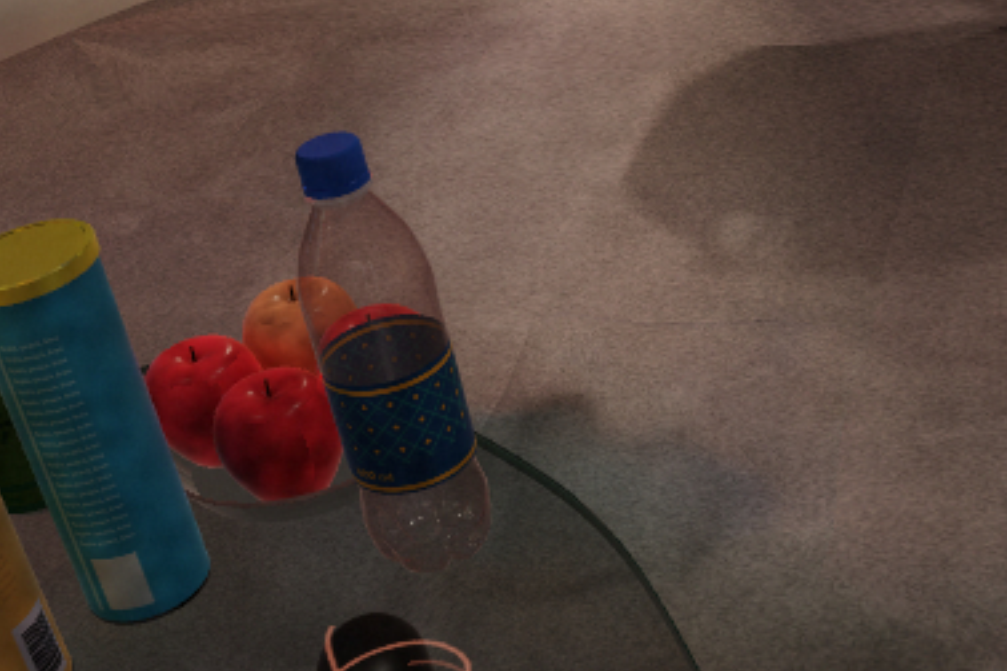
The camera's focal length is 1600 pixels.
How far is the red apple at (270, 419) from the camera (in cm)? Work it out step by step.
Real size ≈ 7.0 cm
Endpoints: (256, 373), (294, 497)
Size in the image = √((294 - 256)² + (497 - 373)²) = 130 px
Depth = focal length × real size / size in the image = 1600 × 7.0 / 130 = 86.2 cm
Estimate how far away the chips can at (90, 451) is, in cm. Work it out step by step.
Real size ≈ 21.0 cm
Endpoints: (12, 229), (150, 620)
Size in the image = √((150 - 12)² + (620 - 229)²) = 415 px
Depth = focal length × real size / size in the image = 1600 × 21.0 / 415 = 81.0 cm
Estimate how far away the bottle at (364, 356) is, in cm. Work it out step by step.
Real size ≈ 6.2 cm
Endpoints: (320, 370), (447, 332)
Size in the image = √((447 - 320)² + (370 - 332)²) = 133 px
Depth = focal length × real size / size in the image = 1600 × 6.2 / 133 = 74.6 cm
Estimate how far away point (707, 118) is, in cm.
214.1
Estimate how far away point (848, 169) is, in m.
1.904
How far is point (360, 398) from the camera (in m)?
0.738
